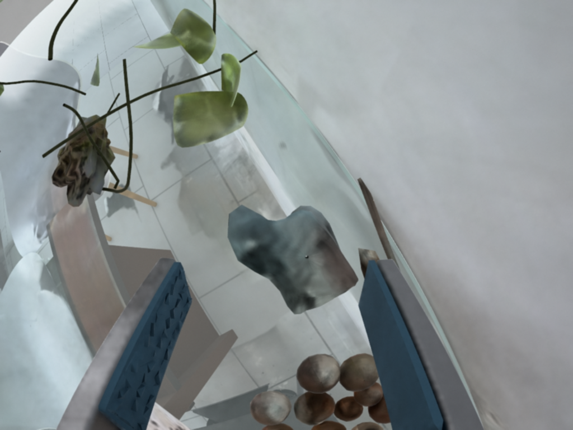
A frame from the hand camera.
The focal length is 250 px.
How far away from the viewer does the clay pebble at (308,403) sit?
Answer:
4.1 inches
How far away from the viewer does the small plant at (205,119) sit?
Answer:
5.6 inches
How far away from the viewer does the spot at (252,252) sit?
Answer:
5.0 inches
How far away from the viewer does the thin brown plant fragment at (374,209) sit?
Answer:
5.2 inches
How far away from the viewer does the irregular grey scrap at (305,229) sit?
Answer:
5.0 inches
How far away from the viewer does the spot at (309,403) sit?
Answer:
4.1 inches
